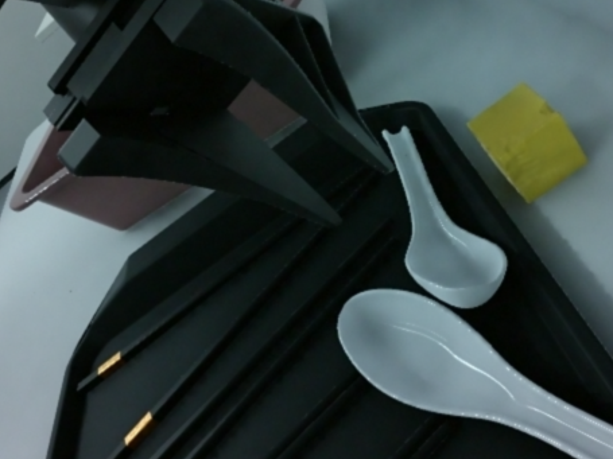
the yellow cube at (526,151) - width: 35 mm
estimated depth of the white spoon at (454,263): 281 mm
